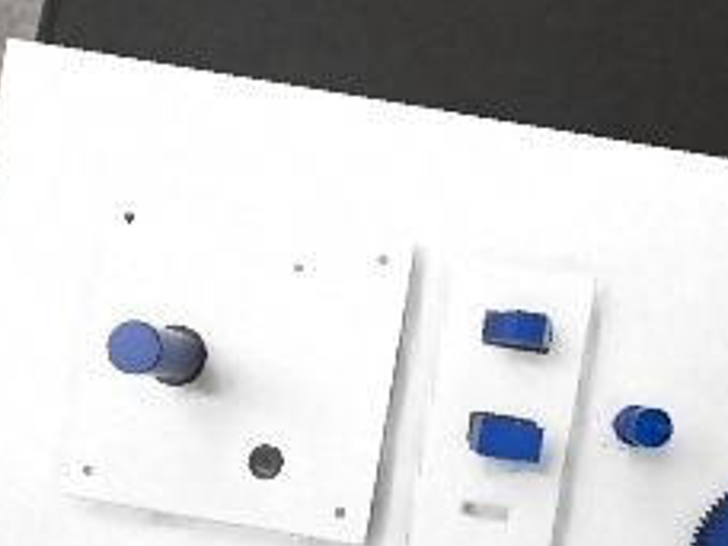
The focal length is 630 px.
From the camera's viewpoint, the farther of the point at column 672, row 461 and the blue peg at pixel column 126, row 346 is the point at column 672, row 461.
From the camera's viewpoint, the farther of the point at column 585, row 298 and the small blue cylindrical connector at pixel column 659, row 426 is the point at column 585, row 298.
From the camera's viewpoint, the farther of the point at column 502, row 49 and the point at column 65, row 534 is the point at column 502, row 49.
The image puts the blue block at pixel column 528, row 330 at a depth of 20.7cm.
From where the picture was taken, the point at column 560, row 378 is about 22.0cm away.
